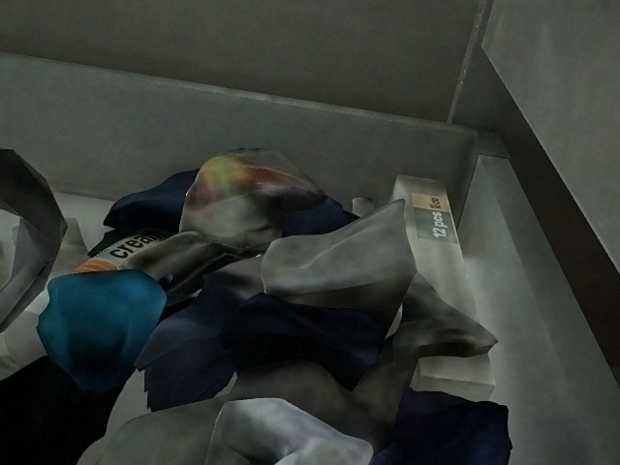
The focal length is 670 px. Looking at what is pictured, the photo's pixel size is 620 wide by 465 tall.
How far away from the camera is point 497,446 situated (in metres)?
0.172

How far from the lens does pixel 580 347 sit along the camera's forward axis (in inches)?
8.54

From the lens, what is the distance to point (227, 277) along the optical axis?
0.251 meters

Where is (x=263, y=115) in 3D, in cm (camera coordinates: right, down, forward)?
(-2.7, -6.6, 37.9)

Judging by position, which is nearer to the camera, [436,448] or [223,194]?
[436,448]

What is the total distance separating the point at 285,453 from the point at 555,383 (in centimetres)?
9.0

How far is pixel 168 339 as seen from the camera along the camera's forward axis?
210 mm

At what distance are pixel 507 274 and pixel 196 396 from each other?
0.441 ft

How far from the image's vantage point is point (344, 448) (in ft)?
0.624

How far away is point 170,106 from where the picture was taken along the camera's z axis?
0.379 m

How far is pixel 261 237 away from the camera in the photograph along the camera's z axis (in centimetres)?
29.3

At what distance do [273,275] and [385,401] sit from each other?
5.7 cm

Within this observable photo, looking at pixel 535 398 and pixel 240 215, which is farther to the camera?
pixel 240 215

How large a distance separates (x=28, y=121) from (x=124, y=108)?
0.187 ft

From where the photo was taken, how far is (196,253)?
0.277 metres

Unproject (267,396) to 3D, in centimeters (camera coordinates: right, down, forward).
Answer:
(-1.3, 5.1, 20.8)

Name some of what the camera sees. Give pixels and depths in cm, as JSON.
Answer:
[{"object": "dark blue cloth", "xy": [274, 323], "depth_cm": 21.1}, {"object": "teal blue cloth", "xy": [80, 323], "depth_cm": 23.0}]

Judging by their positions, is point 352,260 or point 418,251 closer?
point 352,260
